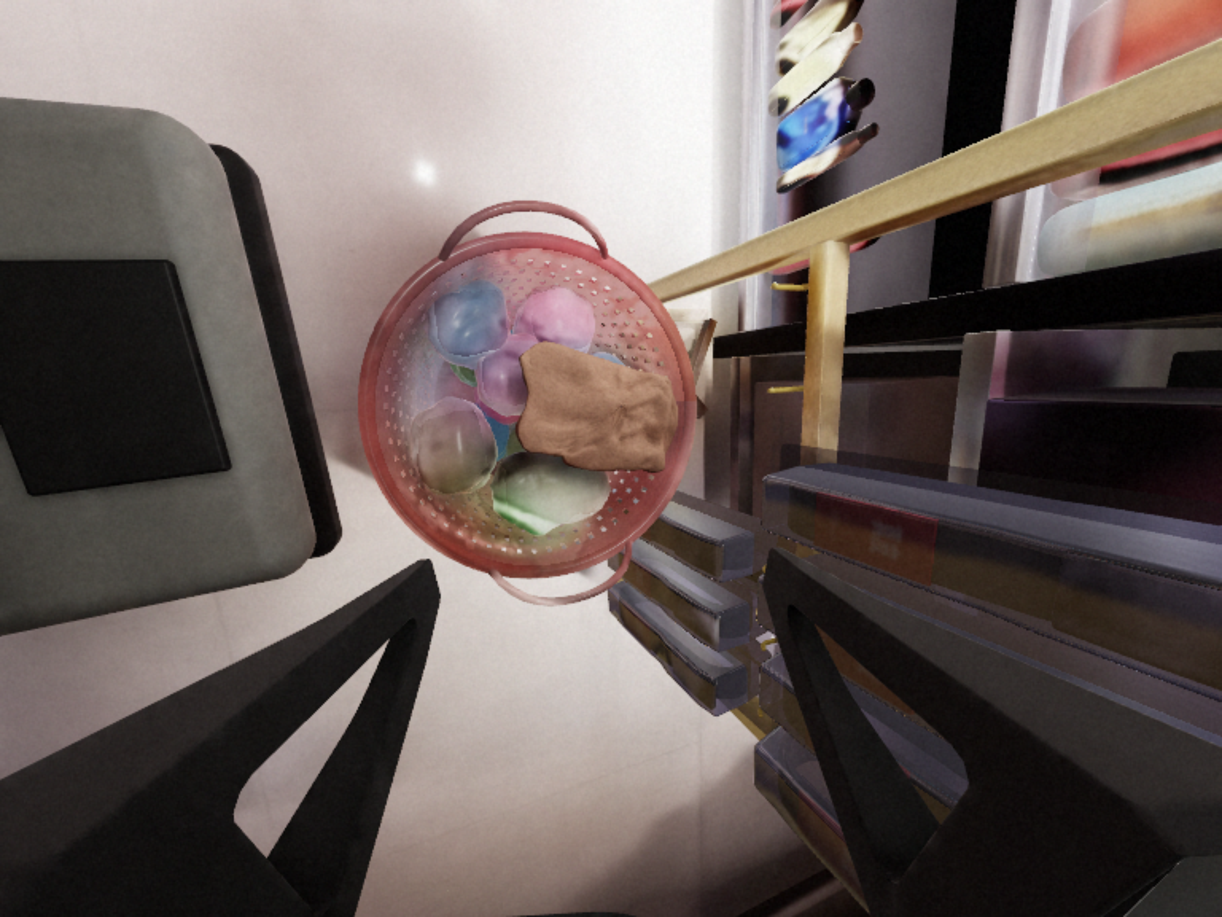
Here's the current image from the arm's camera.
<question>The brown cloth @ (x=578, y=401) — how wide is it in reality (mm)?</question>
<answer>About 116 millimetres.</answer>
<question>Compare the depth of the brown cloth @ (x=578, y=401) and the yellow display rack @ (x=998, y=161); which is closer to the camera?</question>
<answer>The yellow display rack.</answer>
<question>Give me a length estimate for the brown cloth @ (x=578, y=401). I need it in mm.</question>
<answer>About 166 millimetres.</answer>
